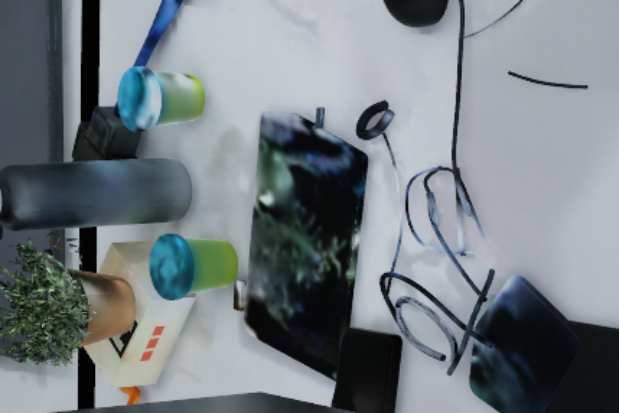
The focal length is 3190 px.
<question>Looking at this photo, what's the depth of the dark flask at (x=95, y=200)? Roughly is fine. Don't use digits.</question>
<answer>three hundred forty-five centimetres</answer>
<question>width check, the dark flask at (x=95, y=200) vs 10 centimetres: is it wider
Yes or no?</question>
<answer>no</answer>
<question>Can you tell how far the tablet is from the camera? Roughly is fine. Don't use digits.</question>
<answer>three hundred thirty-four centimetres</answer>
